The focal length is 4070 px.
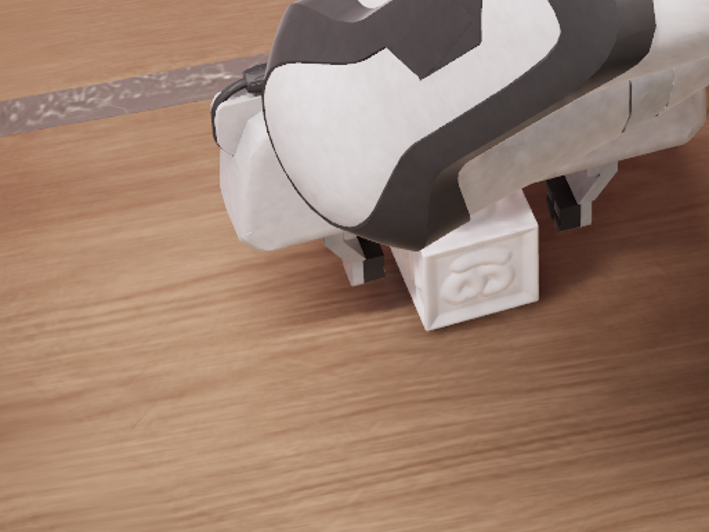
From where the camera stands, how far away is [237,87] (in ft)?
5.268

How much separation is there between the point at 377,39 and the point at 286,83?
6.4cm

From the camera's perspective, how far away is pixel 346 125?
56.33 inches

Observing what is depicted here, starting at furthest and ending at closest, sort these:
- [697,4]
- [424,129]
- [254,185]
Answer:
[254,185] > [424,129] > [697,4]

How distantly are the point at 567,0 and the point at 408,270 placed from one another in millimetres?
450

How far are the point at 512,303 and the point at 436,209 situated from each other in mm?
292

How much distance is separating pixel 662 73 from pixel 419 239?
4.26 inches

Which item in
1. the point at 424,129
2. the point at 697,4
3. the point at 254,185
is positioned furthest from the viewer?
the point at 254,185

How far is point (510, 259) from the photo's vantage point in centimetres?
170.9

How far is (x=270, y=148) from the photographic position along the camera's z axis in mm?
1614

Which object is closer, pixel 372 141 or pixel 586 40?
pixel 586 40

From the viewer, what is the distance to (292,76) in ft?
4.758

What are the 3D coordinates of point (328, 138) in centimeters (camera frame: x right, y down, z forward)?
(-0.9, -4.5, 144.0)

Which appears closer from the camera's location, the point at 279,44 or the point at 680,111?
the point at 279,44

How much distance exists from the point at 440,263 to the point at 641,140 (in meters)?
0.099

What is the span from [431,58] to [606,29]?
0.096 m

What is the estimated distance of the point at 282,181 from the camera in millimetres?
1630

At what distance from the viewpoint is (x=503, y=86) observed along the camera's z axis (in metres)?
1.350

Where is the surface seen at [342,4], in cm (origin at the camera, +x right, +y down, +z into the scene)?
(-0.4, -9.3, 144.4)

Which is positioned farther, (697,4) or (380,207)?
(380,207)

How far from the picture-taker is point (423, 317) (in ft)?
5.661

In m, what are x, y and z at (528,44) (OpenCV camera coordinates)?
(0.057, -0.072, 1.327)

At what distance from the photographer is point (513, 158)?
145.4 centimetres
